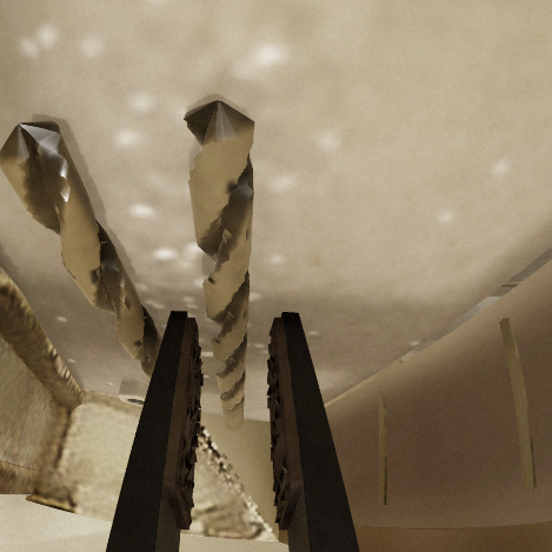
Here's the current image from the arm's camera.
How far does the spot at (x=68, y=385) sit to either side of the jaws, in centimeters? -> 6.9 cm left
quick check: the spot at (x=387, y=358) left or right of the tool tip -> Right
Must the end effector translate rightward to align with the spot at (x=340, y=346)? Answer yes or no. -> Yes
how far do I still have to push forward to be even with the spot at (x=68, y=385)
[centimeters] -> Approximately 2.3 cm
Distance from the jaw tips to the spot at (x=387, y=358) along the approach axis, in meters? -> Approximately 0.007 m
